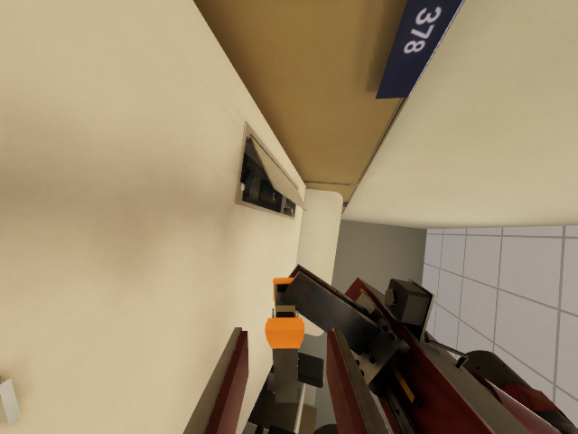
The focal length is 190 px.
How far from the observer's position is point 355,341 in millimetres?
137

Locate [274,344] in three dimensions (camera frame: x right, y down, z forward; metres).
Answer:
(-0.008, 0.072, 0.107)

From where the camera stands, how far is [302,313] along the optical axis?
5.39 inches

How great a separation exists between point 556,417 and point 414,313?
0.674 feet

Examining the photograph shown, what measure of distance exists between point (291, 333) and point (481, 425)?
8.7cm

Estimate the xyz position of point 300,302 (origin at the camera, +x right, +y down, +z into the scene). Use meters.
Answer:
(0.008, 0.061, 0.136)

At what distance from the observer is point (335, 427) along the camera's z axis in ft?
1.209

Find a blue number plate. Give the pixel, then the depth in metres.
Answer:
[426, 37], 0.220 metres

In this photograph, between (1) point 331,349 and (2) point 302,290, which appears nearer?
(1) point 331,349

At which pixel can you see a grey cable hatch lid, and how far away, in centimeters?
(272, 181), 33.2 centimeters

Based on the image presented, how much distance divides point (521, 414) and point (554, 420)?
0.086 meters

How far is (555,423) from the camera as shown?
0.176 meters

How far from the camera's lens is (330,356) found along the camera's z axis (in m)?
0.083

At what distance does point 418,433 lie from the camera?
0.095 meters

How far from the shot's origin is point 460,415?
0.088 meters

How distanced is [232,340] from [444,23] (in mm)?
345

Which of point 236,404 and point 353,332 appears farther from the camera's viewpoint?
point 353,332

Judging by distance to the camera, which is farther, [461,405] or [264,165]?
[264,165]

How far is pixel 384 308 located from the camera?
163 mm
